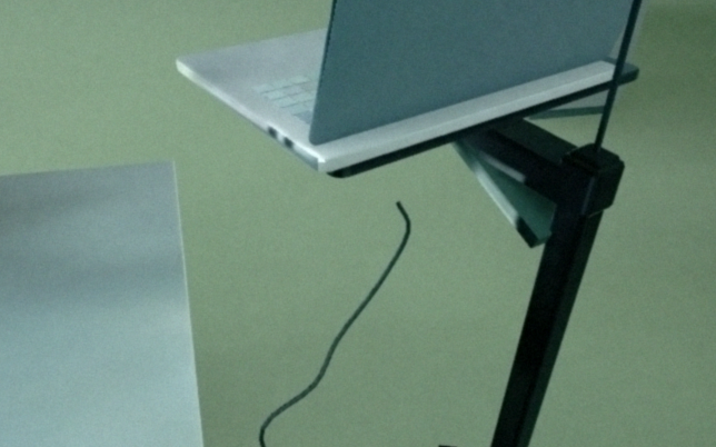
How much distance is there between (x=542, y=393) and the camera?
67.9cm

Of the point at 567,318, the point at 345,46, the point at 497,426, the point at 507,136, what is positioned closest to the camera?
the point at 345,46

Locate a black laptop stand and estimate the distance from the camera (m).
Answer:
(569, 212), 0.550 m

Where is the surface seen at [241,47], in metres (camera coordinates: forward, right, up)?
(0.663, -0.116, 0.177)

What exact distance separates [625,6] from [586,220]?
0.212m

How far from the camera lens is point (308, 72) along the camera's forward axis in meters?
0.609

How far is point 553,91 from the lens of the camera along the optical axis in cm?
59.5

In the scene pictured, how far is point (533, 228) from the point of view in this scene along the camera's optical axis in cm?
57.0

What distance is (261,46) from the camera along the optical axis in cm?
66.7

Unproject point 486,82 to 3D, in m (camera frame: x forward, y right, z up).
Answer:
(0.557, 0.107, 0.118)

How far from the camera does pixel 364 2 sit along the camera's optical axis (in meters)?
0.411

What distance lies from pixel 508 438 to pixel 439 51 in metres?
0.432

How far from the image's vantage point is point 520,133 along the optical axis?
580 millimetres

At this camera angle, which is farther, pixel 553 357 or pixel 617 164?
pixel 553 357

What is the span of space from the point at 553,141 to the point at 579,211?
2.79 inches

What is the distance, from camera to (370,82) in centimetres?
46.9

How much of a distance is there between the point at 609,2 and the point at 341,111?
283 millimetres

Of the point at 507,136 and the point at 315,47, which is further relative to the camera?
the point at 315,47
